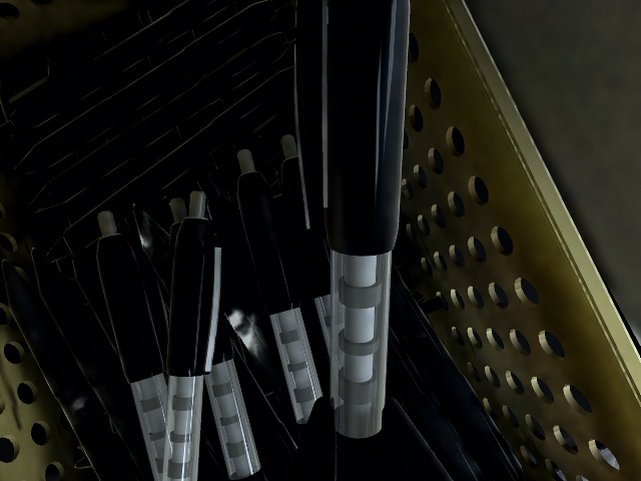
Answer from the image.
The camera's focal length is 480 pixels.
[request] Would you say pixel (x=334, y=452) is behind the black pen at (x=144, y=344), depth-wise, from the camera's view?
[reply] No
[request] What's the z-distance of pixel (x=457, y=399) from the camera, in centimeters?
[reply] Approx. 15.9 centimeters
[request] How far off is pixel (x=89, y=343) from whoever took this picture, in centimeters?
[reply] Approx. 15.9 centimeters
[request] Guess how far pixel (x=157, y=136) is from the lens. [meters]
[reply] Approx. 0.204 meters
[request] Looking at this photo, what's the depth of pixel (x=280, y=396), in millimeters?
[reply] Approx. 159 millimeters
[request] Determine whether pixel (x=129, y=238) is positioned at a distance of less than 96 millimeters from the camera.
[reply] No
